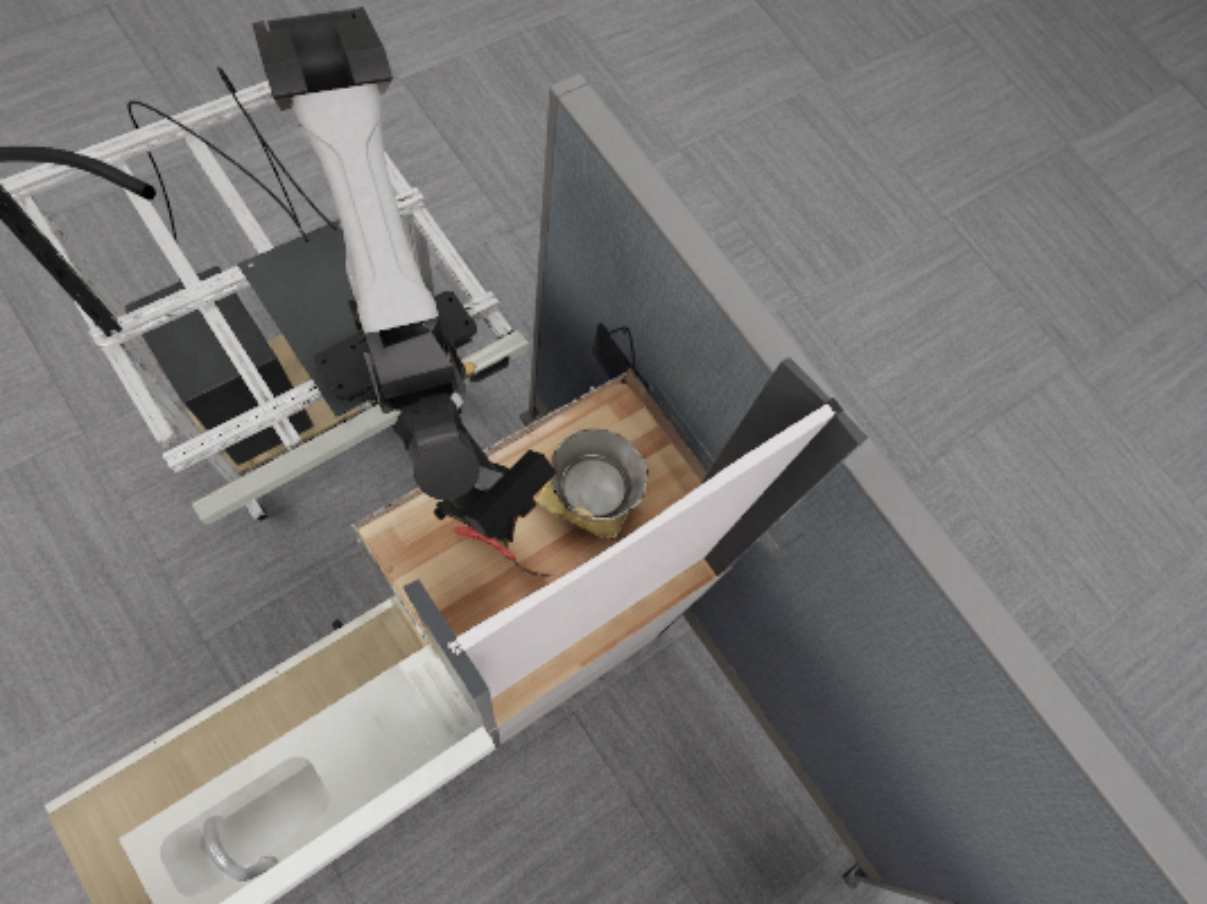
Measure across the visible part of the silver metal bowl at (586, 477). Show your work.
True size ≈ 11.6 cm
Opposite edges: (597, 429), (597, 522)
Apparent size = 522 − 429 = 93 px
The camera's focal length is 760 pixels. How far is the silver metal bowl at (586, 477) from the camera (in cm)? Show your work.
Depth = focal length × true size / apparent size = 760 × 11.6 / 93 = 94.8 cm
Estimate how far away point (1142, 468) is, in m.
1.824
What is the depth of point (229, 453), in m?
1.385
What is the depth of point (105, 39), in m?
1.784
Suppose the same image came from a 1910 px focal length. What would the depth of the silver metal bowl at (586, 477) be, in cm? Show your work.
Depth = focal length × true size / apparent size = 1910 × 11.6 / 93 = 238.2 cm
